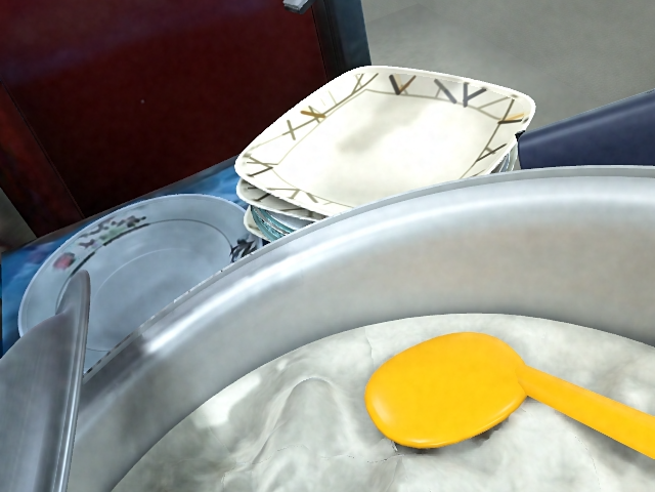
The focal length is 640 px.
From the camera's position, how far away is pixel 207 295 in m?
0.345

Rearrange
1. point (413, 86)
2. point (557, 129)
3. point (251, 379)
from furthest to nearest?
point (413, 86), point (557, 129), point (251, 379)

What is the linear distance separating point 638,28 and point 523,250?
1828 millimetres

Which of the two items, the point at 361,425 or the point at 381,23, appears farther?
the point at 381,23

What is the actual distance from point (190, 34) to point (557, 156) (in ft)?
2.120

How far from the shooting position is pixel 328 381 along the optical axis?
33.5 cm

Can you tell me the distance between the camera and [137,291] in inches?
23.86

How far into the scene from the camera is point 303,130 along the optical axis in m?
0.606

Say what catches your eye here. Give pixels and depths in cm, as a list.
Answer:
- rice scoop [425, 379]: 32.1 cm

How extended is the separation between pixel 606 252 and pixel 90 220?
1.890 ft

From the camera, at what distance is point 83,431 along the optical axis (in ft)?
1.012

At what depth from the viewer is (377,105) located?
62.6 cm

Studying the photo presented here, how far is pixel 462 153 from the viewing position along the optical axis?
54.6 centimetres

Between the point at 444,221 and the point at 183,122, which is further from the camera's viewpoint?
the point at 183,122

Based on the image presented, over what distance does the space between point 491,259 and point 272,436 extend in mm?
145

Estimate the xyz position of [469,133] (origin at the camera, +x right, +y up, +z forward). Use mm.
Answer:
(125, 99, 563)

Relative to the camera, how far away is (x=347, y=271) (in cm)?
34.8

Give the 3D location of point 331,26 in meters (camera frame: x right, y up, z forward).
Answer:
(0.005, 0.333, 0.967)
